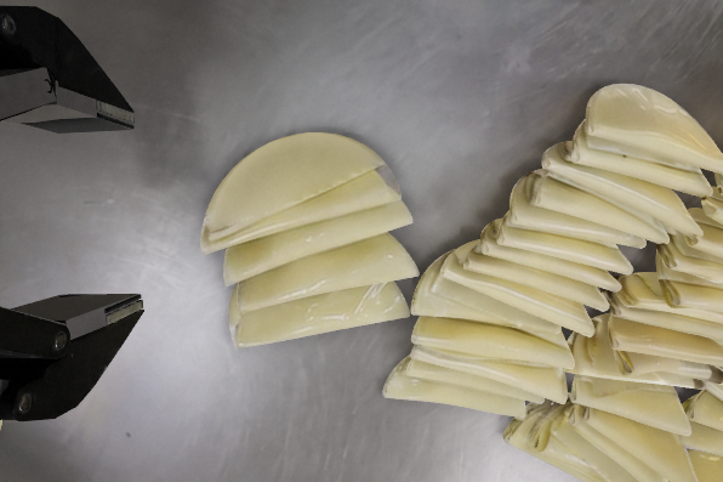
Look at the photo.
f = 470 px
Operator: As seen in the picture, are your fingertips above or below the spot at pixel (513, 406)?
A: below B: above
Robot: B
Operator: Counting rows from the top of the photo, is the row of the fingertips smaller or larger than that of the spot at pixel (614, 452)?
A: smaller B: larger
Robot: A
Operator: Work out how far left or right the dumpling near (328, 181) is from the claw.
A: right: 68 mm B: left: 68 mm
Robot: A
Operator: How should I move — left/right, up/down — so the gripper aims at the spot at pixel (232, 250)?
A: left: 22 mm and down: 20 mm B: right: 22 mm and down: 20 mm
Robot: B
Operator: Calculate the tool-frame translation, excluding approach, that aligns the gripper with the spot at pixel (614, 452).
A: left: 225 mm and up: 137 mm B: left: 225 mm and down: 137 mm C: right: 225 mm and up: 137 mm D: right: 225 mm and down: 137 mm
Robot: D
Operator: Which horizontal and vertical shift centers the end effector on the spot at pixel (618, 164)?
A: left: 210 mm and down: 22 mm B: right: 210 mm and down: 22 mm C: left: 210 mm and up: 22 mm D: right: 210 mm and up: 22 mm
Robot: D
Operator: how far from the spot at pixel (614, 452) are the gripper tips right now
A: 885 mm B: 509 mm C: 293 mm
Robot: C
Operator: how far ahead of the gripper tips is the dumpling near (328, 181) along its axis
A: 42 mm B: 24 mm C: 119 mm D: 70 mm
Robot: D
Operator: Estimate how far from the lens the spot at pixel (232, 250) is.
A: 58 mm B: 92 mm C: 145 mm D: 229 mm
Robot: D
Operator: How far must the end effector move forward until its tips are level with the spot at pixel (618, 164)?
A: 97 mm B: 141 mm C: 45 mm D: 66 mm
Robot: A
